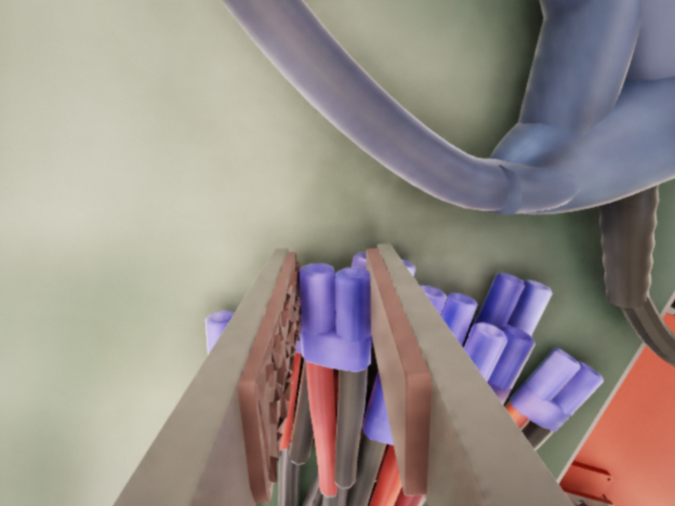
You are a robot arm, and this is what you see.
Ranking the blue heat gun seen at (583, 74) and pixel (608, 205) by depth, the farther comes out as pixel (608, 205).
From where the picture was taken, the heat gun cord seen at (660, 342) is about 99 millimeters away.
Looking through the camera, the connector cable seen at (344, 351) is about 90 millimeters away.
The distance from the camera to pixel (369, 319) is 89 millimeters.
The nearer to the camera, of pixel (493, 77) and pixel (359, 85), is pixel (359, 85).
